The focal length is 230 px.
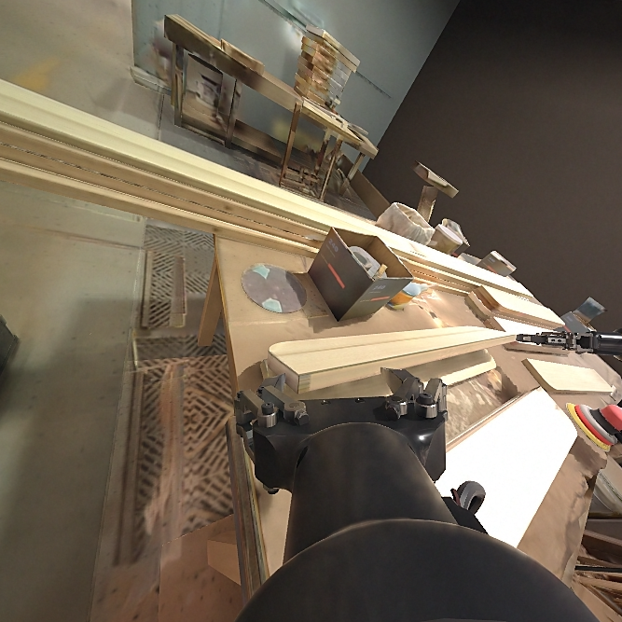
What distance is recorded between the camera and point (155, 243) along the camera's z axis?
4.366ft

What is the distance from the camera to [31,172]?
31.8cm

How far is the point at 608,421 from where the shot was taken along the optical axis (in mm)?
566

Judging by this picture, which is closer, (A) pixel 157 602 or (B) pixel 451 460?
(B) pixel 451 460

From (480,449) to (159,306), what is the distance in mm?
1255

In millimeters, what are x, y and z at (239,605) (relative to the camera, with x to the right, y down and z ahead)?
(-197, 813, 643)

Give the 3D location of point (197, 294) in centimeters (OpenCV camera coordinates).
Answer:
(-60.4, -8.9, 123.9)

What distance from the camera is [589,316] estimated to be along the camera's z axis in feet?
3.427

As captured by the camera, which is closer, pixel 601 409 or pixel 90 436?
pixel 601 409

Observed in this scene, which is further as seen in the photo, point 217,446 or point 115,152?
point 217,446

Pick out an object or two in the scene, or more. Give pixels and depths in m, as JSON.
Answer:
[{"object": "grey sanding disc", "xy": [289, 294], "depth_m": 0.415}, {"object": "long board", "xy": [34, 176], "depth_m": 0.317}, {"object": "wooden board", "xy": [317, 370], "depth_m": 0.216}, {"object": "dark cardboard box", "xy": [336, 289], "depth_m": 0.418}]

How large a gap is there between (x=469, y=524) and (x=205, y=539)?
963mm

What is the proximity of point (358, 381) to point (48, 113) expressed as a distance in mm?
574

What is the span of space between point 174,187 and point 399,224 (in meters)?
0.663

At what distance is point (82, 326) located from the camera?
93.0 centimetres

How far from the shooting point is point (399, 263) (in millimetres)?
444

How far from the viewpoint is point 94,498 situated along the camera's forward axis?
0.673 meters

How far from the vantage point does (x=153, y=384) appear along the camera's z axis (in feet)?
2.913
